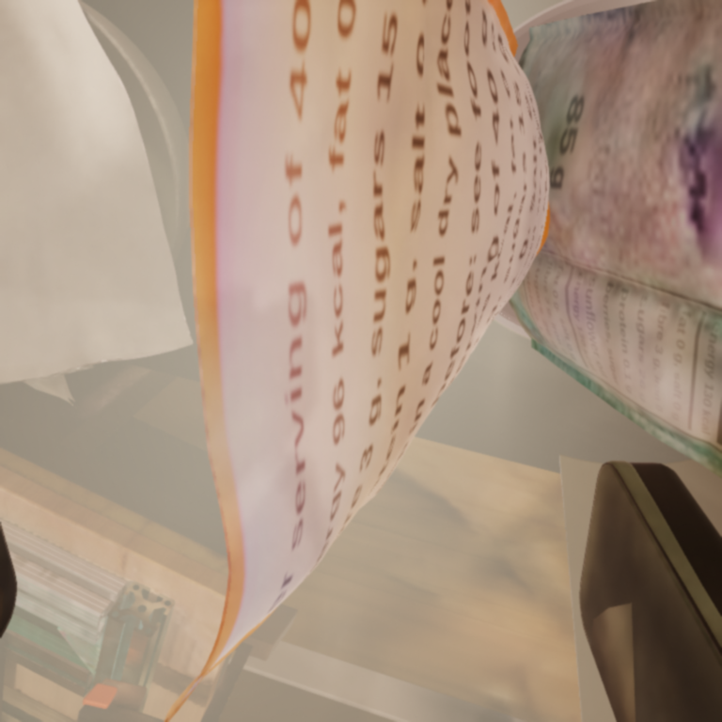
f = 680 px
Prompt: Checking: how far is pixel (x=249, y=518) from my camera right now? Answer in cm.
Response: 10 centimeters

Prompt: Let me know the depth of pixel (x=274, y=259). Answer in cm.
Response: 9 centimeters

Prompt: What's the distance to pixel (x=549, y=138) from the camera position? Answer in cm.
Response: 24 centimeters

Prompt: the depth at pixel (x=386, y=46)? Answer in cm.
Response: 10 centimeters

